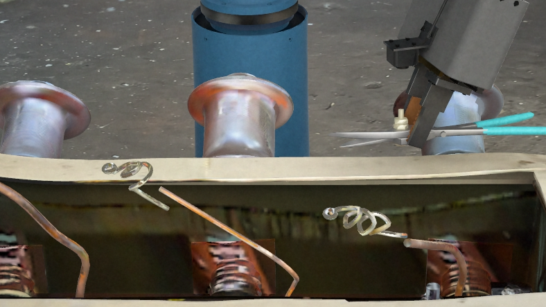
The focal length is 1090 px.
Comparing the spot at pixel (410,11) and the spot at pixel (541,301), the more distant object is the spot at pixel (410,11).
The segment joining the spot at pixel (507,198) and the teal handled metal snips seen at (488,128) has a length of 9.4 cm.
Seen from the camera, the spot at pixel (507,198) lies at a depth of 109.2 cm.
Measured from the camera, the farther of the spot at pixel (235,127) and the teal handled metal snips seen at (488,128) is the spot at pixel (235,127).
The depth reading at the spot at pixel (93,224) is 111.8 cm.
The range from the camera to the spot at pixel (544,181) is 104.2 cm.
